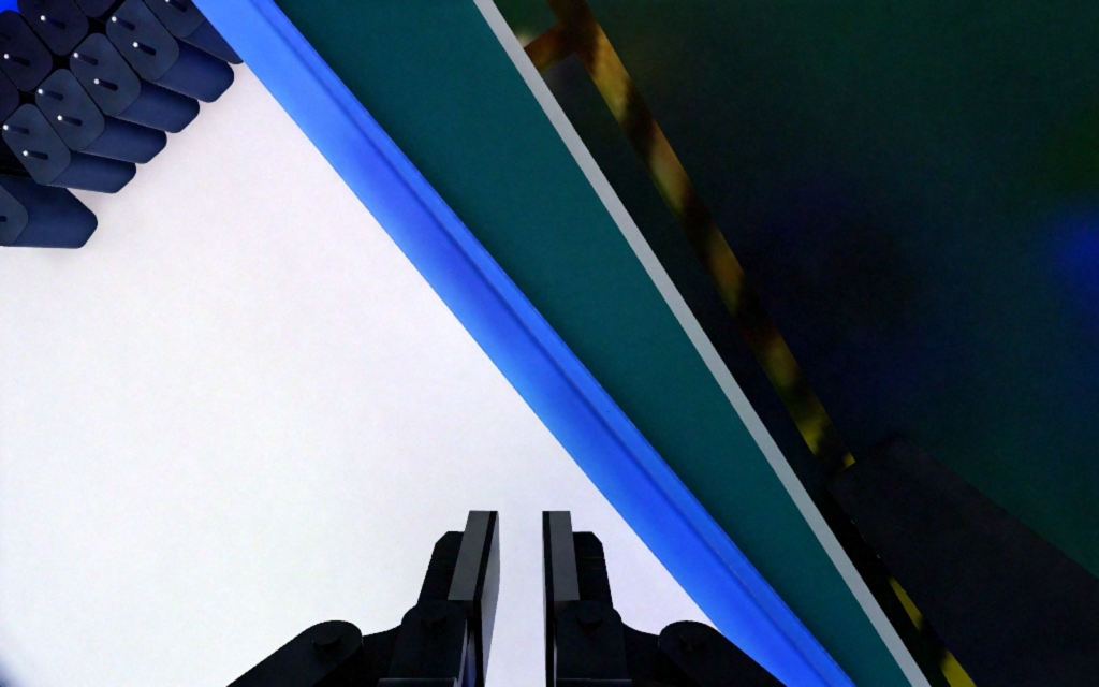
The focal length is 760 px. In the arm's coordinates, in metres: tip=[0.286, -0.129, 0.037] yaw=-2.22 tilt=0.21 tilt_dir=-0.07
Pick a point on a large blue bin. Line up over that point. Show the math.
Large blue bin: pixel (546, 385)
Going straight down, the gripper lands at: (568, 428)
Gap right in the picture ~ -0.009 m
Gap up in the picture ~ 0.017 m
Picture right, in the arm's axes = (cos(yaw), sin(yaw)) = (cos(-2.22), sin(-2.22)) = (-0.605, -0.797)
Picture up, in the arm's axes = (-sin(yaw), cos(yaw)) = (0.797, -0.605)
Move = gap right * picture right + gap up * picture up = -0.009 * (-0.605, -0.797) + 0.017 * (0.797, -0.605) = (0.019, -0.003) m
Goal = tip + move = (0.286, -0.129) + (0.019, -0.003) = (0.305, -0.132) m
Length of the move = sqrt(0.019**2 + (-0.003)**2) = 0.019 m
Lined up to begin with (within 0.02 m)? 0.019 < 0.02, so yes
